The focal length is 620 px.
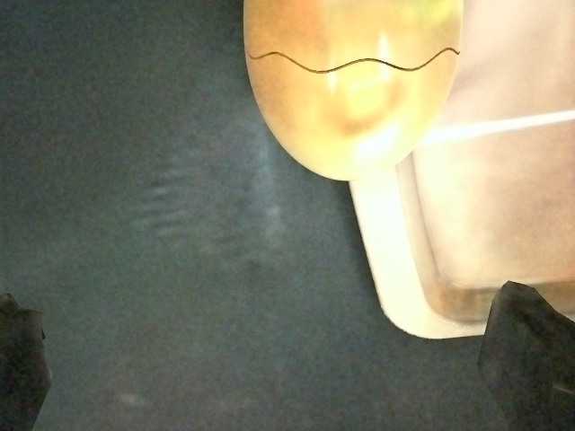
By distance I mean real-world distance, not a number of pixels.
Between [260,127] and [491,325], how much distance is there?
3.99 inches

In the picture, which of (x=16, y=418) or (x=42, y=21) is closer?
(x=16, y=418)

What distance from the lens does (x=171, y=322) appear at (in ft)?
0.677

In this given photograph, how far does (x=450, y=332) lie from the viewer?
19.0cm

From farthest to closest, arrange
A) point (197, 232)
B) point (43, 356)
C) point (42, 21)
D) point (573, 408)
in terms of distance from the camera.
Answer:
point (197, 232), point (42, 21), point (43, 356), point (573, 408)

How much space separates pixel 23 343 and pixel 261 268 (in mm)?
116

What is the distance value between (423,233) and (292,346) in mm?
62

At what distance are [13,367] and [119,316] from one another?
12.9 centimetres

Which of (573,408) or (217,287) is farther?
(217,287)

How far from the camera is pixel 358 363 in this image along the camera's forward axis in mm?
214

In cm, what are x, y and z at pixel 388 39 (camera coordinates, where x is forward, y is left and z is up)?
(10.5, -1.7, 3.0)

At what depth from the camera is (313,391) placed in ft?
0.725

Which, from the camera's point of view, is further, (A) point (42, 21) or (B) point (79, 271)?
(B) point (79, 271)

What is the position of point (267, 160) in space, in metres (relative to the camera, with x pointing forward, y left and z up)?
(0.177, 0.006, 0.016)

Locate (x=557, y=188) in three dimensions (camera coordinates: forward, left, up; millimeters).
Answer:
(177, -77, 8)

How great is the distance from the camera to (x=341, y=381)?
8.59 inches

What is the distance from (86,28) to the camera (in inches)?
6.27

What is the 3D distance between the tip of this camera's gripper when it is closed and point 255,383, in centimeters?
13.5

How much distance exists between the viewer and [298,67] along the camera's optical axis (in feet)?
0.360

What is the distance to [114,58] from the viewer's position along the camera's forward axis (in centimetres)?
16.3

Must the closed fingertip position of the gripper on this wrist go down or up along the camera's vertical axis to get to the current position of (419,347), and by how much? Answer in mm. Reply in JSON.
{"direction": "down", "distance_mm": 29}

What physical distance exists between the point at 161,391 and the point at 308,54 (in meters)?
0.155

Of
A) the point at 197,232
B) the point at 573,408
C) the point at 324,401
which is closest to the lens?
the point at 573,408

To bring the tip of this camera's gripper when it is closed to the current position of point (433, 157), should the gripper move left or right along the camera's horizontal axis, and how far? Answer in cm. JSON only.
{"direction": "right", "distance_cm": 4.4}

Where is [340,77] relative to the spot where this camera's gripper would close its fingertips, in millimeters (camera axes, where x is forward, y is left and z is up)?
(16, -12, 41)

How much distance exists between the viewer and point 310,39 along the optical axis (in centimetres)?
10.7

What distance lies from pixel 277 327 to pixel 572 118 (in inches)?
4.33
